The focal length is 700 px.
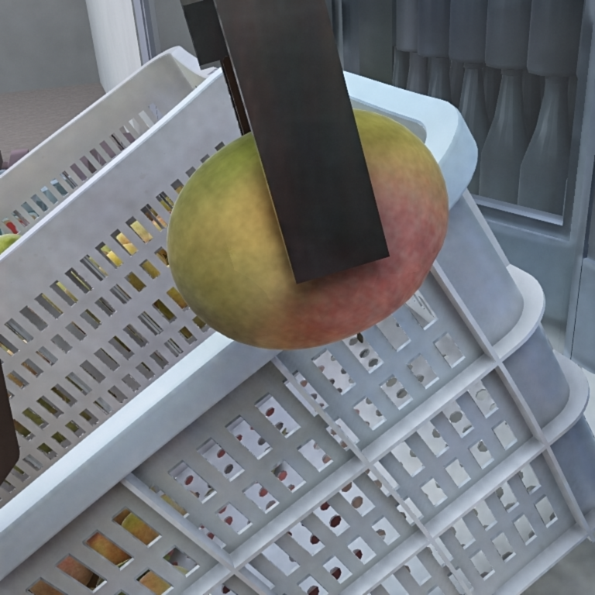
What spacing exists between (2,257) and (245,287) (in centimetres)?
50.0

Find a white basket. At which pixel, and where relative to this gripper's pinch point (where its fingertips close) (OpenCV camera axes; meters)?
(517, 375), offset (0.110, 0.031, 0.282)

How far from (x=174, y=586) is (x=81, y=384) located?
1.059ft

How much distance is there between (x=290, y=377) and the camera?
1.003 feet

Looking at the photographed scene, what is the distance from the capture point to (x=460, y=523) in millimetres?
491

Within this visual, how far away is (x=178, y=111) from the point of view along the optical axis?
57.1 centimetres

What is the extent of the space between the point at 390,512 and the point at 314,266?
28.9 cm

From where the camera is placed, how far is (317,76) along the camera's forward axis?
0.110 meters

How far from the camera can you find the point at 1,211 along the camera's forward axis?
902mm

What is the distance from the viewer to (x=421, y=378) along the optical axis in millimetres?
709

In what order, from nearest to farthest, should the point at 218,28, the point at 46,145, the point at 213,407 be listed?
the point at 218,28 → the point at 213,407 → the point at 46,145

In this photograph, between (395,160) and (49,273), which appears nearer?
(395,160)

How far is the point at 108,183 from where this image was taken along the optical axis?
57.3 cm

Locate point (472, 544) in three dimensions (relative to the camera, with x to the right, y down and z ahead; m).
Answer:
(0.102, 0.143, 0.408)

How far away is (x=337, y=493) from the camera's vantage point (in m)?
0.357

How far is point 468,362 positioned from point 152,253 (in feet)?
1.121

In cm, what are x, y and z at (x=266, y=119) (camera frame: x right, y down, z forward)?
(-0.5, -2.8, 11.0)

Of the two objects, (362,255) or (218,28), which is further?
(218,28)
